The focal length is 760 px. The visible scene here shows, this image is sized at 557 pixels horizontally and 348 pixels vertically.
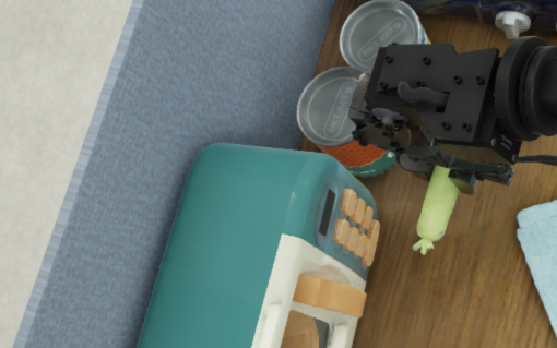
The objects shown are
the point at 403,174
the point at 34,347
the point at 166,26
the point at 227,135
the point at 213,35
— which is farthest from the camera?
the point at 403,174

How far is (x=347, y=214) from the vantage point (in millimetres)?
548

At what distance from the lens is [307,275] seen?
505mm

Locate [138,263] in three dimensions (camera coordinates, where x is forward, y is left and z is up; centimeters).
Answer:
(51.6, 9.5, -6.1)

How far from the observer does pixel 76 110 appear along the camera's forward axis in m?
1.696

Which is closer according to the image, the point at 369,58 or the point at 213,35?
the point at 213,35

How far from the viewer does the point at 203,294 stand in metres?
0.499

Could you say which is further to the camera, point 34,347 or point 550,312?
point 550,312

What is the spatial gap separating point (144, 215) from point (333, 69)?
0.191m

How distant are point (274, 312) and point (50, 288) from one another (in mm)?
137

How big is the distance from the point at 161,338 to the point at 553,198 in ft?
1.029

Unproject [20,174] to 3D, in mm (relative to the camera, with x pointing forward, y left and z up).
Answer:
(1710, 583, 0)

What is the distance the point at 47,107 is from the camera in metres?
1.733

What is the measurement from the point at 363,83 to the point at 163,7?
140 mm

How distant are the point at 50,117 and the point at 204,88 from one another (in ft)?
4.141

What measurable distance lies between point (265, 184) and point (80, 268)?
0.430 ft

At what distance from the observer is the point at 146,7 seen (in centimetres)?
47.4

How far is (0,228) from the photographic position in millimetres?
1688

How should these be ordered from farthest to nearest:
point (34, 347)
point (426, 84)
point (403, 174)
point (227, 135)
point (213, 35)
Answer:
1. point (403, 174)
2. point (227, 135)
3. point (213, 35)
4. point (34, 347)
5. point (426, 84)

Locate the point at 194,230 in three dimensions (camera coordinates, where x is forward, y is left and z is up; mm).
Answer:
(516, 57, -39)

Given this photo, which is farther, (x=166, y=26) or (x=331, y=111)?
(x=331, y=111)

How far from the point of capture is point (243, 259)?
49.6 centimetres

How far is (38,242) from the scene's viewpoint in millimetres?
1635
